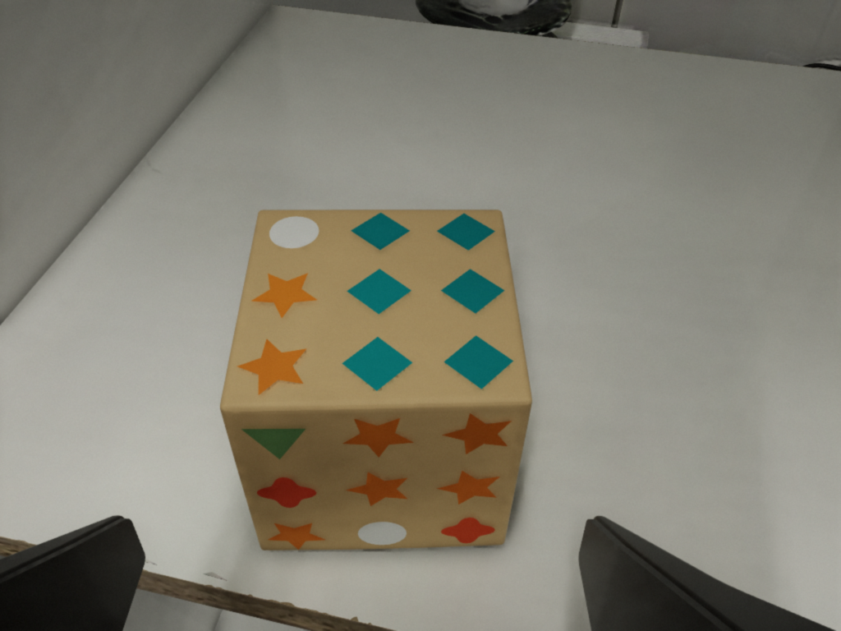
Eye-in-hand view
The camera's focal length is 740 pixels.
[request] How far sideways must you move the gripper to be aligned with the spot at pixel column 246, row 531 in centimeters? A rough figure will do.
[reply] left: 3
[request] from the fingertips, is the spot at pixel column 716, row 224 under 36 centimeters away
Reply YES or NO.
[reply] YES.
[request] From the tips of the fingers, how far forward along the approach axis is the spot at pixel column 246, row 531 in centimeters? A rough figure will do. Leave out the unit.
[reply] 3
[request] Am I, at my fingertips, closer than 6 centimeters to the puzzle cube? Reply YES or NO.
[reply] YES.
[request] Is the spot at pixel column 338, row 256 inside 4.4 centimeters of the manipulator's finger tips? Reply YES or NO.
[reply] NO.
